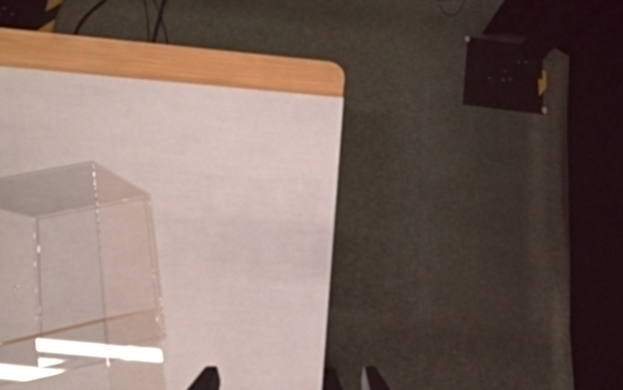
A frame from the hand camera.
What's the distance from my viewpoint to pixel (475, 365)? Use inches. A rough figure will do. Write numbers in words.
thirty-seven inches
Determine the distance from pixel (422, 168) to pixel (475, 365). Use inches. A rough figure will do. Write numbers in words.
twenty-nine inches
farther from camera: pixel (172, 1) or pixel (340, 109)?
pixel (172, 1)
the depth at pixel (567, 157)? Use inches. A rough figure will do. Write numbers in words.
forty-seven inches
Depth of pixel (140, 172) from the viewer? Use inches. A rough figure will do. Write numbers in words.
sixteen inches
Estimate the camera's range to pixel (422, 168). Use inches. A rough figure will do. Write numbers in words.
forty-six inches
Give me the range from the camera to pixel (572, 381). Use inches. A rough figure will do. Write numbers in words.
thirty-seven inches
